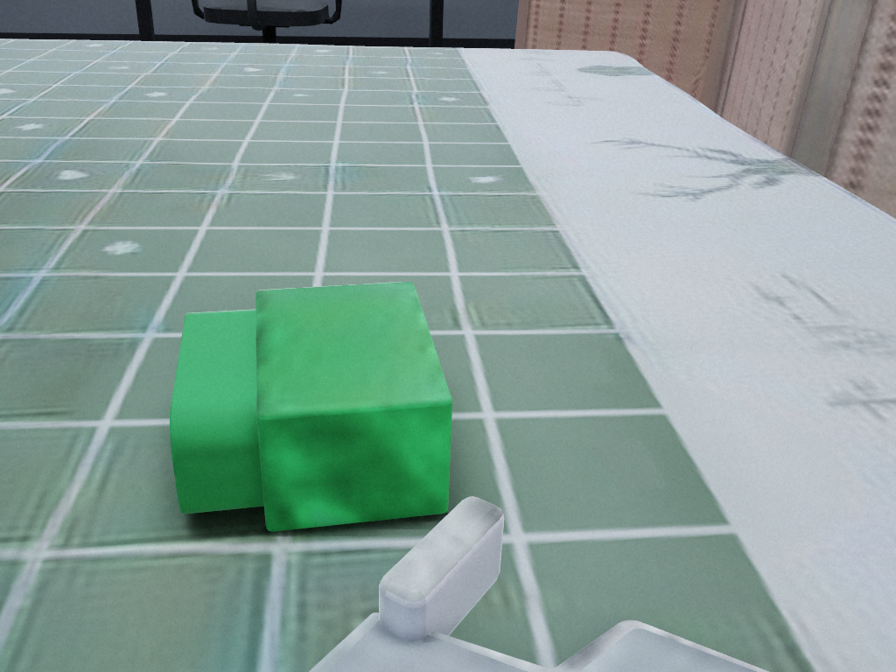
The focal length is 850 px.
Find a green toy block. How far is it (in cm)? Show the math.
Position in the image: (338, 452)
Edges: (169, 416), (452, 399)
Size in pixels = sqrt((452 - 169)^2 + (416 - 399)^2) = 284 px
Actual size ≈ 5.7 cm
Depth = focal length * actual size / size in pixels = 850 * 5.7 / 284 = 17.1 cm
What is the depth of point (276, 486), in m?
0.17
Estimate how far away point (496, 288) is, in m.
0.30
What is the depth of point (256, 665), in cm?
14.8
